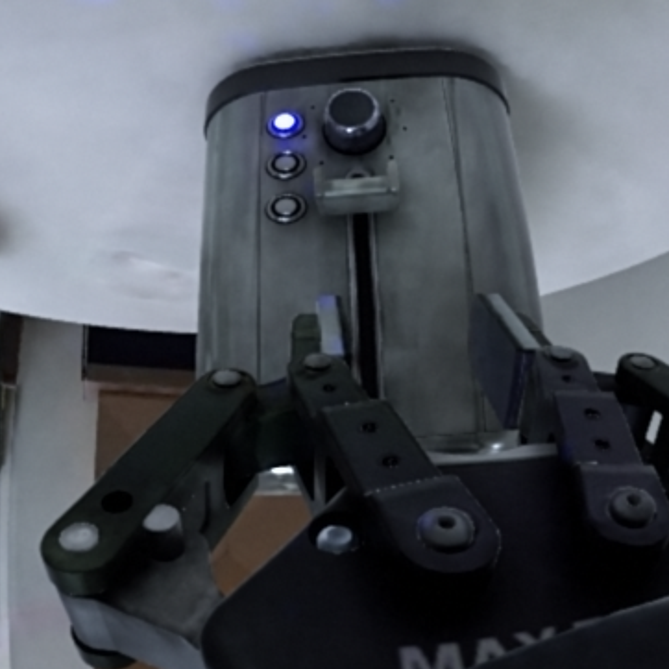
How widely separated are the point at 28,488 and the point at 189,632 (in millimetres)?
1392

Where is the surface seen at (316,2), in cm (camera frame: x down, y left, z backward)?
(-13.7, 0.6, -22.6)

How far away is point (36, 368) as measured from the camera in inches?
51.84

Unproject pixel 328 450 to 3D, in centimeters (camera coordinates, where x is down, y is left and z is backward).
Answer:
(1.9, 0.1, -9.8)

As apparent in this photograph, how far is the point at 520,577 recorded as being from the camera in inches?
2.93

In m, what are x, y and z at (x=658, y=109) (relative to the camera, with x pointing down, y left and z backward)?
(-0.124, -0.191, -0.303)

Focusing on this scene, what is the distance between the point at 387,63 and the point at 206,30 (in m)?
0.081

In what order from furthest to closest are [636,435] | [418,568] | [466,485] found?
1. [636,435]
2. [466,485]
3. [418,568]

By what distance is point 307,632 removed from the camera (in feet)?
0.220

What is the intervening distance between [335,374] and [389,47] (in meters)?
0.196

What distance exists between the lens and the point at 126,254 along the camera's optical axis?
19.19 inches

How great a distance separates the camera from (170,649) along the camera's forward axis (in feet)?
0.240

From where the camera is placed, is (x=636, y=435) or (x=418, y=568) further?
(x=636, y=435)

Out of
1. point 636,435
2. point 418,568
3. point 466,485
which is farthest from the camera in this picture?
point 636,435

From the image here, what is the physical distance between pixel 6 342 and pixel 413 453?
3.092ft

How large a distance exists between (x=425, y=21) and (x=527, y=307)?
0.429 feet

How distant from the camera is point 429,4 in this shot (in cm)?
22.9

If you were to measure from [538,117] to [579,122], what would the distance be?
2.8 cm

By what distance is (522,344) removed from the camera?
13.5 centimetres

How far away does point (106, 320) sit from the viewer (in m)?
0.684

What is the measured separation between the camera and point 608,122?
12.54 inches

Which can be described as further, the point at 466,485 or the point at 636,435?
the point at 636,435
